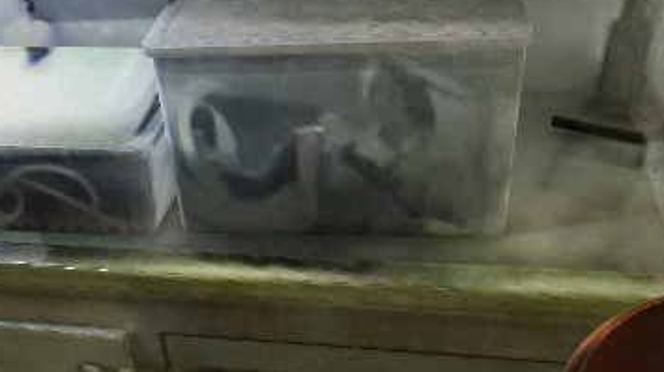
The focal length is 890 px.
Prompt: In the actual world, the translucent storage box at [404, 128] is how far from pixel [425, 189]?
Response: The distance is about 8.5cm.

Prompt: What depth would a depth sensor at the camera report for pixel [167, 71]?
Response: That's 100.7cm.

Prompt: What's the straight distance from pixel [547, 367] over to pixel [85, 187]?
Response: Approximately 59.2cm.

Prompt: pixel [64, 66] further from lens than pixel [547, 367]
Reply YES or NO.
Response: YES.

Prompt: Distance of pixel [326, 171] relative to pixel [64, 66]?
Response: Around 46.3cm, point to point.

